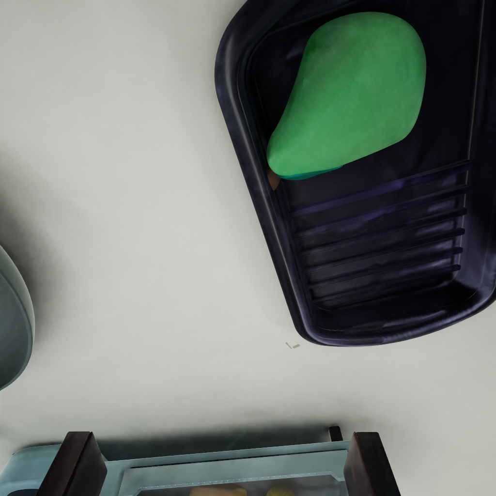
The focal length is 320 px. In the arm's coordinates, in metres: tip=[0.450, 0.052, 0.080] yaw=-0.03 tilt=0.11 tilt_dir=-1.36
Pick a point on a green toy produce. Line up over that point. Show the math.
Green toy produce: at (337, 74)
Spot straight below the gripper: (232, 211)
Gap right in the picture ≈ 0.044 m
Gap up in the picture ≈ 0.088 m
Picture right, in the arm's axes = (cos(yaw), sin(yaw)) = (cos(-0.03), sin(-0.03)) = (1.000, -0.030)
Picture up, in the arm's axes = (-sin(yaw), cos(yaw)) = (0.030, 1.000)
Move = gap right × picture right + gap up × picture up = 0.044 × (1.000, -0.030) + 0.088 × (0.030, 1.000) = (0.047, 0.087) m
New position = tip + move = (0.450, 0.052) + (0.047, 0.087) = (0.497, 0.139) m
Distance to move = √(0.047² + 0.087²) = 0.099 m
Lined up to begin with (within 0.02 m)? 0.099 ≥ 0.02, so no
